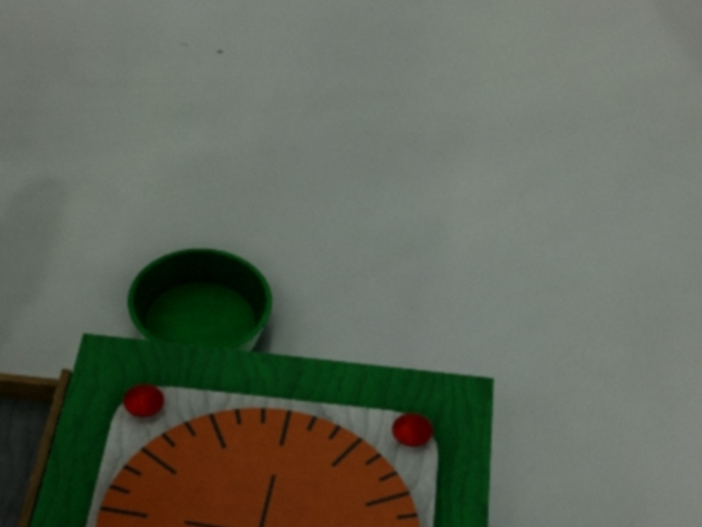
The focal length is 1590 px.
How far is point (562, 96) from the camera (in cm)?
95.3
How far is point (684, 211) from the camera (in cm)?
89.4
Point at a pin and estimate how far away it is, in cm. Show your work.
Pixel: (412, 427)
Endpoints: (391, 430), (433, 430)
Size in the image = 433 − 391 = 42 px
True size ≈ 1.6 cm
Depth = focal length × true size / size in the image = 1590 × 1.6 / 42 = 60.6 cm
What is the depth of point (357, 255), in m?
0.851
